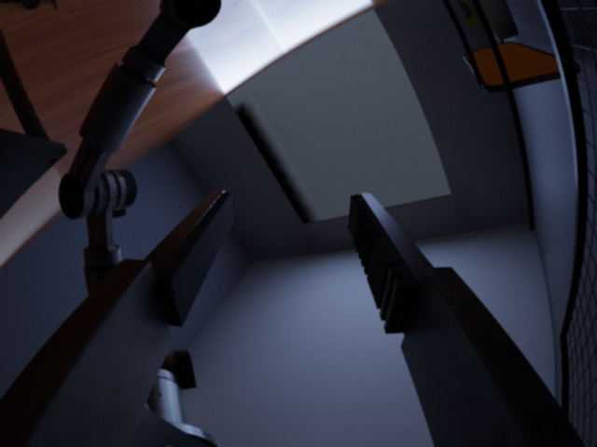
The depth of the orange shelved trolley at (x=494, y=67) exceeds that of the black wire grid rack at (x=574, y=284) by 20 cm.
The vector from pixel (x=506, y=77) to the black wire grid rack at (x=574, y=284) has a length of 63 cm.
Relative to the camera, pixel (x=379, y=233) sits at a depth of 7 cm.
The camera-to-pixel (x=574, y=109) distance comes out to 37 cm.
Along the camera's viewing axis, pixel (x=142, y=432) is 17 cm out.
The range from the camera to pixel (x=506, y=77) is 55 cm.
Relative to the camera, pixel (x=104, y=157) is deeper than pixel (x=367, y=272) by 21 cm.
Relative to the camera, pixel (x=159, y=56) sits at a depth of 26 cm.
